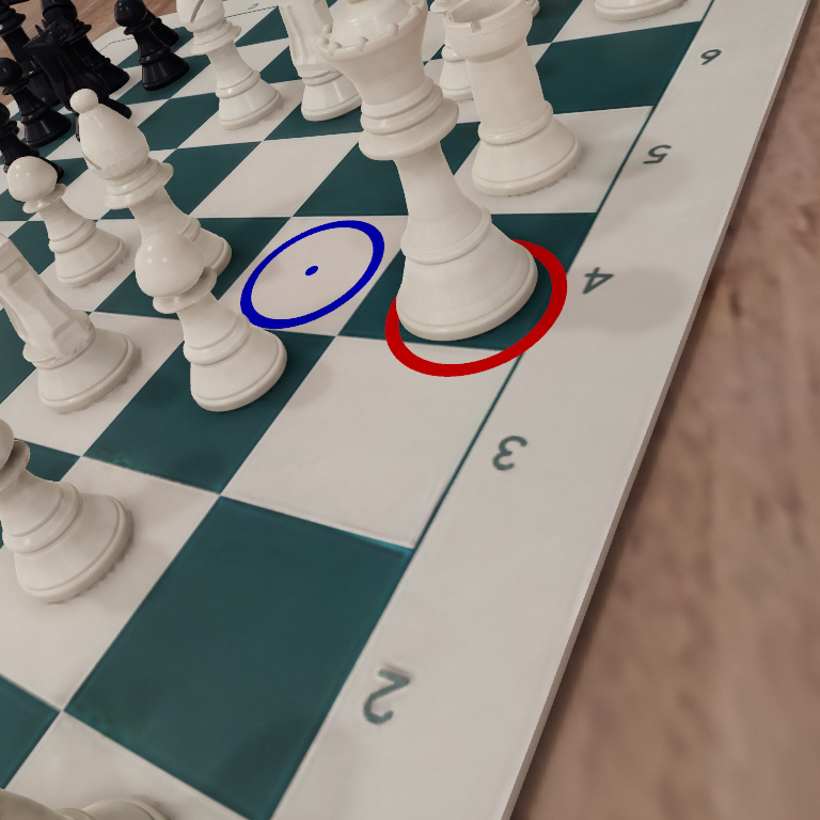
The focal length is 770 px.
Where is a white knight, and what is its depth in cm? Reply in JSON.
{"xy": [68, 348], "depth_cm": 15.4}
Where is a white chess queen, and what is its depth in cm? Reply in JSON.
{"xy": [473, 271], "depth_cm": 12.8}
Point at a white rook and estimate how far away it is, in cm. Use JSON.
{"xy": [518, 146], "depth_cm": 15.4}
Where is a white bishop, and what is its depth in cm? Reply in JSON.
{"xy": [107, 139], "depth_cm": 15.8}
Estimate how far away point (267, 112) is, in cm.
23.9
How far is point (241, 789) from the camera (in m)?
0.090
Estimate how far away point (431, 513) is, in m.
0.108
